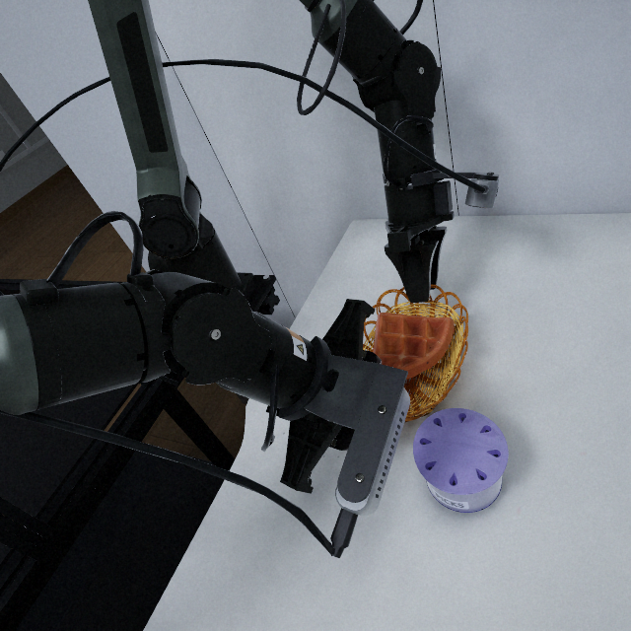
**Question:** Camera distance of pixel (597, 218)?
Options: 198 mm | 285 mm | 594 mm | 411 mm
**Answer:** 594 mm

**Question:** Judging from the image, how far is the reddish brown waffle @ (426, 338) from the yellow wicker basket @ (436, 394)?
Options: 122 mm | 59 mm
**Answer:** 59 mm

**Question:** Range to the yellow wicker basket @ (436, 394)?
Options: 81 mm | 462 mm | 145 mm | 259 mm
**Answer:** 462 mm

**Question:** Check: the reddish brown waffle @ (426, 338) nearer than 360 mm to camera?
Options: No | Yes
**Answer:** No

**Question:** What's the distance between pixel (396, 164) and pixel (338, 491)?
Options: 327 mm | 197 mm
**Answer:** 327 mm

